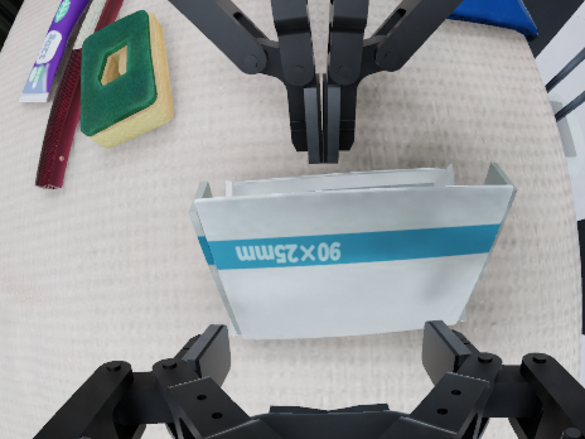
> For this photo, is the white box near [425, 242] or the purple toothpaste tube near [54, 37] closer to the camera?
The white box.
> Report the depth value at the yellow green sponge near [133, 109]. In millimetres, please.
217 millimetres.
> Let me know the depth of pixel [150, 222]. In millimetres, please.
234 millimetres.
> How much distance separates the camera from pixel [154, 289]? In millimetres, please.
225 millimetres.
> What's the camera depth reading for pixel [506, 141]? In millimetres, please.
222 millimetres.
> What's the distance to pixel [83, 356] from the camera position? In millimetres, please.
221 millimetres.
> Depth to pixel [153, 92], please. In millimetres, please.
217 millimetres.
